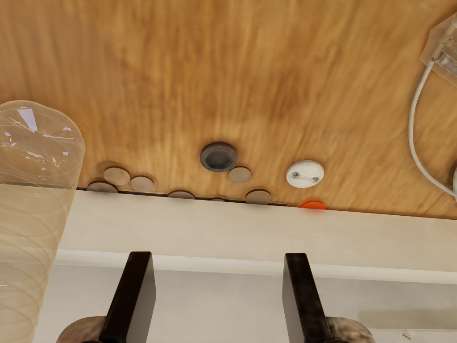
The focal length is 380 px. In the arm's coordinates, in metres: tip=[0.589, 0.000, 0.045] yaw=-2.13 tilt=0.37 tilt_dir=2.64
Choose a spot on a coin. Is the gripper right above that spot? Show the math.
Coin: at (124, 176)
Where the gripper would land: (217, 71)
Error right in the picture ≈ -0.072 m
Error up in the picture ≈ -0.088 m
Picture right, in the arm's axes = (cos(yaw), sin(yaw)) = (cos(-2.13), sin(-2.13)) = (-0.531, -0.848)
Picture up, in the arm's axes = (-sin(yaw), cos(yaw)) = (0.848, -0.531)
Move = error right * picture right + error up * picture up = -0.072 * (-0.531, -0.848) + (-0.088) * (0.848, -0.531) = (-0.036, 0.108) m
Goal = tip + move = (0.589, 0.000) + (-0.036, 0.108) = (0.553, 0.108) m
Distance to move = sqrt((-0.036)^2 + 0.108^2) = 0.114 m
Lined up (within 0.02 m)? 0.114 >= 0.02, so no
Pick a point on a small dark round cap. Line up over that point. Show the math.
Small dark round cap: at (217, 155)
Where the gripper would land: (217, 71)
Error right in the picture ≈ -0.002 m
Error up in the picture ≈ -0.066 m
Picture right, in the arm's axes = (cos(yaw), sin(yaw)) = (cos(-2.13), sin(-2.13)) = (-0.531, -0.848)
Picture up, in the arm's axes = (-sin(yaw), cos(yaw)) = (0.848, -0.531)
Move = error right * picture right + error up * picture up = -0.002 * (-0.531, -0.848) + (-0.066) * (0.848, -0.531) = (-0.055, 0.037) m
Goal = tip + move = (0.589, 0.000) + (-0.055, 0.037) = (0.534, 0.037) m
Distance to move = sqrt((-0.055)^2 + 0.037^2) = 0.066 m
Lined up before moving (within 0.02 m)? 0.066 >= 0.02, so no
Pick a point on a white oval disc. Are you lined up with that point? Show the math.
White oval disc: at (312, 172)
Where the gripper would land: (217, 71)
Error right in the picture ≈ 0.068 m
Error up in the picture ≈ -0.085 m
Picture right, in the arm's axes = (cos(yaw), sin(yaw)) = (cos(-2.13), sin(-2.13)) = (-0.531, -0.848)
Picture up, in the arm's axes = (-sin(yaw), cos(yaw)) = (0.848, -0.531)
Move = error right * picture right + error up * picture up = 0.068 * (-0.531, -0.848) + (-0.085) * (0.848, -0.531) = (-0.108, -0.013) m
Goal = tip + move = (0.589, 0.000) + (-0.108, -0.013) = (0.481, -0.013) m
Distance to move = sqrt((-0.108)^2 + (-0.013)^2) = 0.109 m
Lined up (within 0.02 m)? 0.109 >= 0.02, so no
